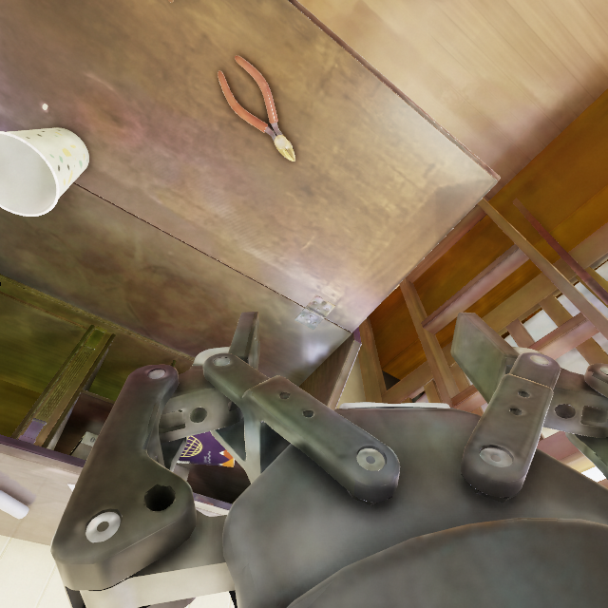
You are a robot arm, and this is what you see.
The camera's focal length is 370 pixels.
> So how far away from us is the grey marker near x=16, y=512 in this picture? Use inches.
Approximately 20.4 in
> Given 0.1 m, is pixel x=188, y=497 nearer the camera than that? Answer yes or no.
Yes
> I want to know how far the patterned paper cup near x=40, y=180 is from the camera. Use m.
Approximately 0.466 m
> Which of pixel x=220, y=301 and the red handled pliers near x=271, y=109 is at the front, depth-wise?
The red handled pliers near x=271, y=109
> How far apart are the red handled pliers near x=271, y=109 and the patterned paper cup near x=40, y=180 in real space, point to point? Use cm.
Approximately 30.4 cm
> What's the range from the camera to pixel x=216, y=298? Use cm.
Approximately 62.8 cm
